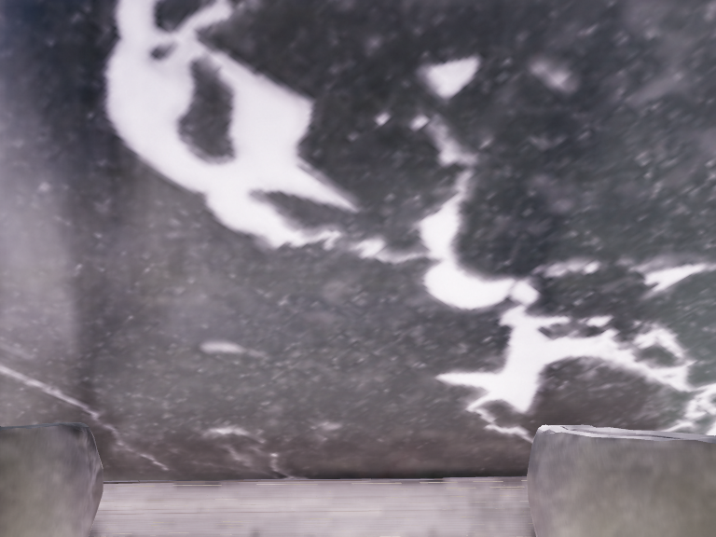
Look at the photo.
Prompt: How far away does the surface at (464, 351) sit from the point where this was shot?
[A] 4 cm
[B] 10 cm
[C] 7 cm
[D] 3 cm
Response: [B]

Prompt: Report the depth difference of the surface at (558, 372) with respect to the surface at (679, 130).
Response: 3 cm

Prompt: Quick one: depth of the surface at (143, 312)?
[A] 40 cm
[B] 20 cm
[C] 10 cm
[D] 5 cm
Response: [C]

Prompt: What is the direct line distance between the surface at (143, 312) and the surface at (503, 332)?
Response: 4 cm

